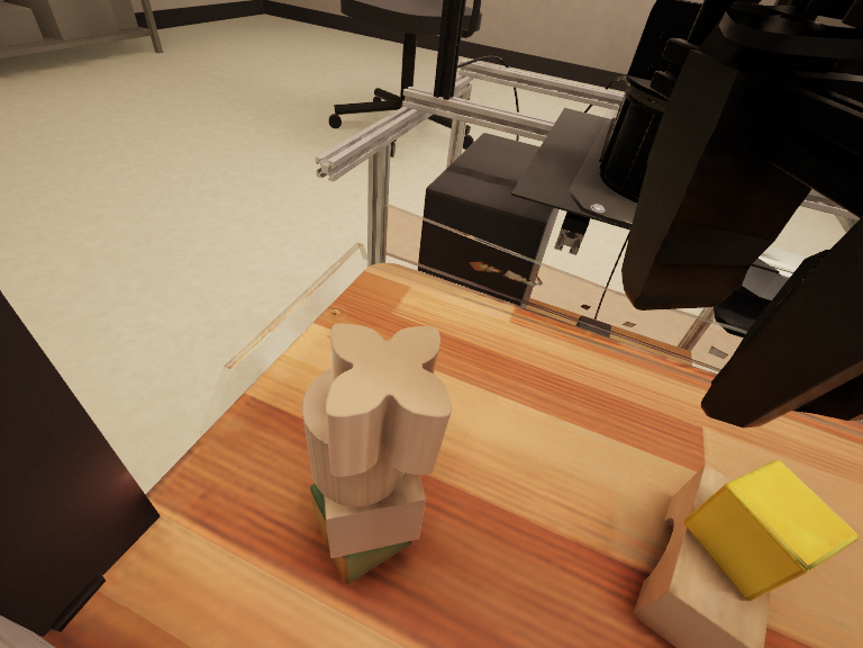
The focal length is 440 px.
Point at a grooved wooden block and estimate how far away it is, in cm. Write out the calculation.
Location: (400, 425)
Edges: (327, 399), (450, 399)
Apparent size = 450 - 327 = 123 px
Actual size ≈ 2.4 cm
Distance = focal length · actual size / apparent size = 440 · 2.4 / 123 = 8.6 cm
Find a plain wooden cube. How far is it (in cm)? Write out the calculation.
Location: (352, 530)
Edges: (327, 524), (424, 503)
Apparent size = √((424 - 327)² + (524 - 503)²) = 99 px
Actual size ≈ 2.8 cm
Distance = focal length · actual size / apparent size = 440 · 2.8 / 99 = 12.4 cm
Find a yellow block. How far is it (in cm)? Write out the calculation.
Location: (769, 501)
Edges: (721, 569), (814, 493)
Apparent size = √((814 - 721)² + (569 - 493)²) = 120 px
Actual size ≈ 3.9 cm
Distance = focal length · actual size / apparent size = 440 · 3.9 / 120 = 14.3 cm
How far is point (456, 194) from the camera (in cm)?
55.2
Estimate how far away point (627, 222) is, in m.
0.32
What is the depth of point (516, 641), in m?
0.15
